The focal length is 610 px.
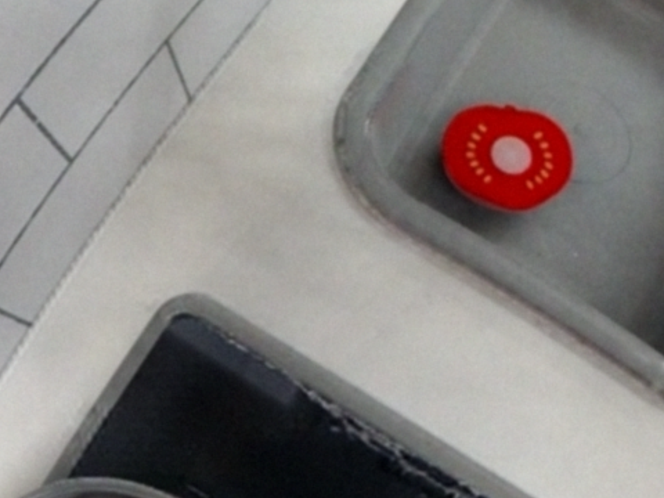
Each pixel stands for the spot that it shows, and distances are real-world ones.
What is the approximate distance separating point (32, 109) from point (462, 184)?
0.558 feet

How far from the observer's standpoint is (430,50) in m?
0.247

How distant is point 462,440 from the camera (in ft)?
0.590

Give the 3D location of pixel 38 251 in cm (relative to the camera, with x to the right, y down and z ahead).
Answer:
(-9.0, -0.1, 17.4)

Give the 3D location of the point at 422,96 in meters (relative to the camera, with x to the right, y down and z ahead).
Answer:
(0.042, -0.070, 0.273)

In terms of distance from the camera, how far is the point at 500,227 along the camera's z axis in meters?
0.271

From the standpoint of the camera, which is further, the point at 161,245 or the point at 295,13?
the point at 295,13

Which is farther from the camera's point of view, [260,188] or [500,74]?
[500,74]

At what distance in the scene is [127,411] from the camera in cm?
17.7

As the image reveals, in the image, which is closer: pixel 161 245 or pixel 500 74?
pixel 161 245

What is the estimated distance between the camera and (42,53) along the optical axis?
0.134 meters

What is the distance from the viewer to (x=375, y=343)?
0.621 feet

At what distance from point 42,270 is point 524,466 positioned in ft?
0.545

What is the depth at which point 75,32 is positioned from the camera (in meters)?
0.142

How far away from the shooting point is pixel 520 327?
0.629 feet

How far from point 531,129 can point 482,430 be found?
13.8 centimetres

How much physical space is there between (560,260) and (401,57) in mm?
117
